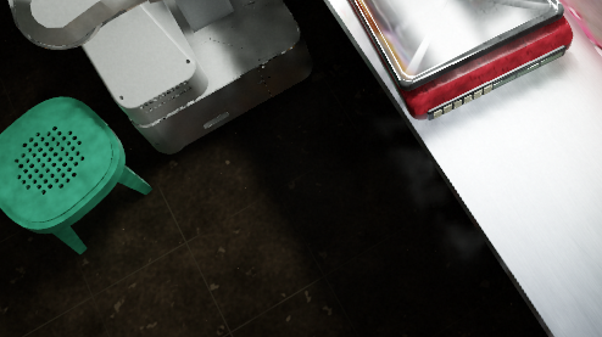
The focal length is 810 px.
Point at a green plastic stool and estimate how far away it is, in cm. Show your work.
Position in the image: (42, 121)
Endpoints: (12, 219), (111, 129)
Apparent size = √((111 - 12)² + (219 - 129)²) = 134 px
True size ≈ 31.7 cm
Depth = focal length × true size / apparent size = 810 × 31.7 / 134 = 191.6 cm
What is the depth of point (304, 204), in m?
2.19
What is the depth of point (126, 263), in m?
2.17
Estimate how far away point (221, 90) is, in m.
2.11
